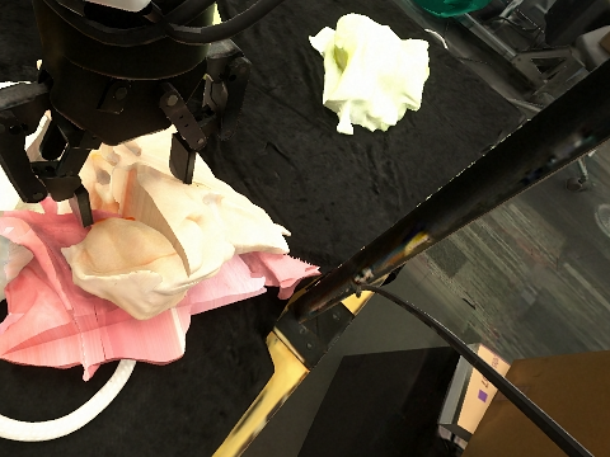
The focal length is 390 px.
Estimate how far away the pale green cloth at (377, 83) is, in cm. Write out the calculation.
Real span ≈ 15.6 cm
Edges: (363, 15), (387, 129)
Span in pixels = √((387 - 363)² + (129 - 15)²) = 116 px
Depth = focal length × real span / span in pixels = 390 × 15.6 / 116 = 52.4 cm
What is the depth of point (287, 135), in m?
0.511
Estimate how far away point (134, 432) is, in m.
0.319
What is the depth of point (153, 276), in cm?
22.1
